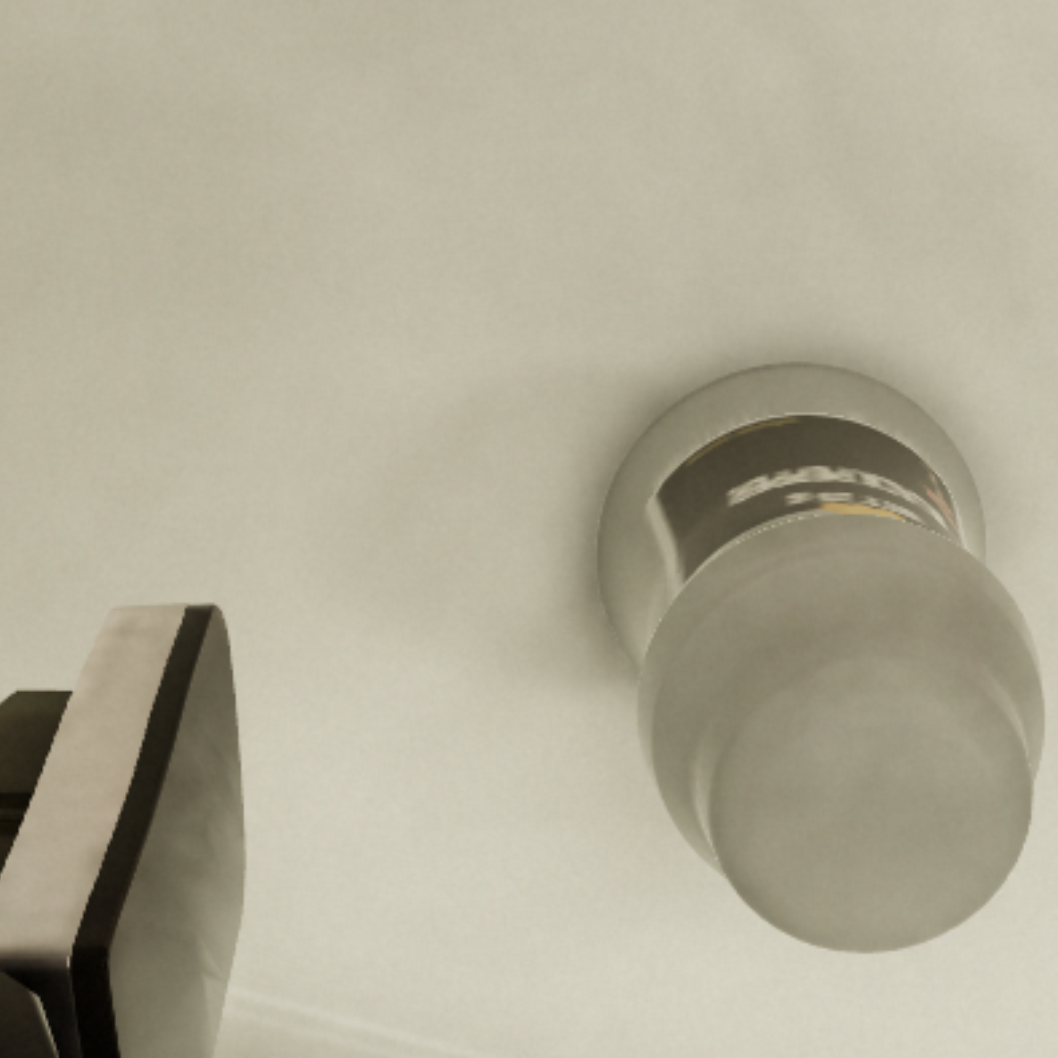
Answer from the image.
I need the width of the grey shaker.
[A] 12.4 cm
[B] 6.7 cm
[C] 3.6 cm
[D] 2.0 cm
[C] 3.6 cm
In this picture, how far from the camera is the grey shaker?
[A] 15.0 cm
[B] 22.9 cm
[B] 22.9 cm
